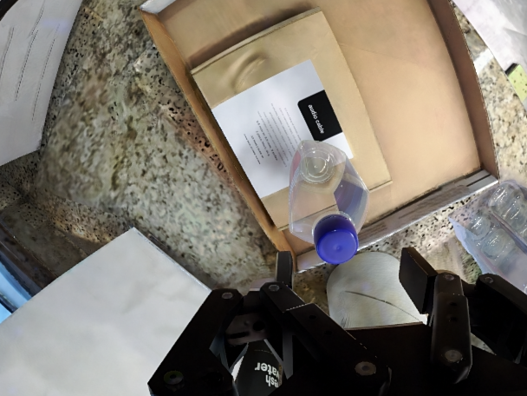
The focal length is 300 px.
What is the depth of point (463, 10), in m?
0.413
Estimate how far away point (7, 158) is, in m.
0.289
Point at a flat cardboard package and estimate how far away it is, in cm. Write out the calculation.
Position in the image: (304, 99)
Edge pixels: (235, 153), (358, 91)
Apparent size = √((358 - 235)² + (153 - 91)²) = 138 px
Real size ≈ 16.1 cm
Distance = focal length · real size / apparent size = 300 · 16.1 / 138 = 35.0 cm
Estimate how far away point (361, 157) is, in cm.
35.7
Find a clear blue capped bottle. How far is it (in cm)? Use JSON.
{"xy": [327, 174], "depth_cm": 23.5}
